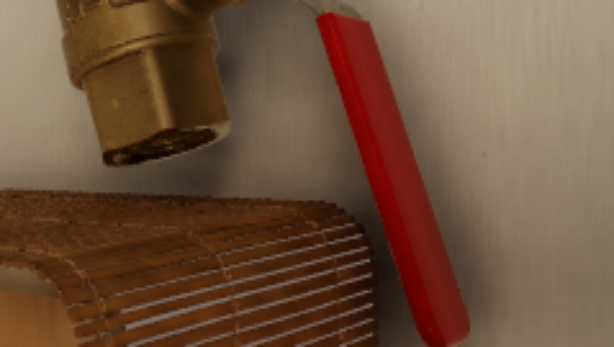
z offset the spot at (235, 32) from the spot at (548, 32) = 4.2 centimetres.
the brass ball valve @ (124, 8) depth estimate = 19.7 centimetres.
camera distance difference the spot at (1, 142) vs the spot at (471, 122) = 8.1 centimetres.
depth at the spot at (515, 68) = 17.9 centimetres.
